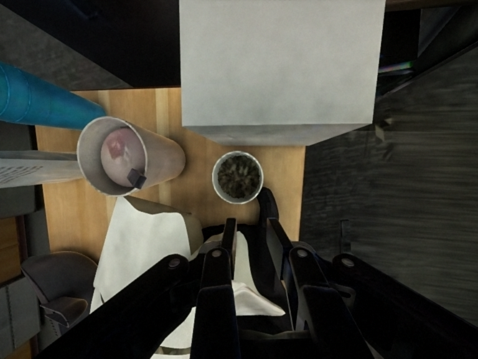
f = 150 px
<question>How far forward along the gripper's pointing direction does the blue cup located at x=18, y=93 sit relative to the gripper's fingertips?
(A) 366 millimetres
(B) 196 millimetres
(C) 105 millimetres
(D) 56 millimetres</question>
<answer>C</answer>
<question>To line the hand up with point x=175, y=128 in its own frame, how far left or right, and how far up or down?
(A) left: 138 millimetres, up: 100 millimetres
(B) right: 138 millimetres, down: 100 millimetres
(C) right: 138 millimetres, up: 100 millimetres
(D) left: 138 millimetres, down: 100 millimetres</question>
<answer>A</answer>
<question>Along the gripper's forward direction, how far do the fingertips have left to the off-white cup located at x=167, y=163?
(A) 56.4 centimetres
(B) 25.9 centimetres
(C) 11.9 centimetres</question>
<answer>C</answer>
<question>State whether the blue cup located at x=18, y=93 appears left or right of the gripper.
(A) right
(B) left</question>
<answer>B</answer>
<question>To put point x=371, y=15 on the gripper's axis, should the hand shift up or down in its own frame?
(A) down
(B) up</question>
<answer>B</answer>
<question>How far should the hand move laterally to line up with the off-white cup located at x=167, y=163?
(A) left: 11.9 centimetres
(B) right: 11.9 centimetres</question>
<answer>A</answer>
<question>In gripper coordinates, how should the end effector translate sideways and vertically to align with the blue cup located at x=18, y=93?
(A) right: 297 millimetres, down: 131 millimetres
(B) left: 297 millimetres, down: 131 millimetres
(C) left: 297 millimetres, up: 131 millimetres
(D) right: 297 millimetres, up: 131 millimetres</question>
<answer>C</answer>
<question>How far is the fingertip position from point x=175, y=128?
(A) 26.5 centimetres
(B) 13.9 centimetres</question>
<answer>A</answer>
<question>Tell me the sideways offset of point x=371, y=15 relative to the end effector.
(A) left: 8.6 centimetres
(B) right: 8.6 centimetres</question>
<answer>B</answer>
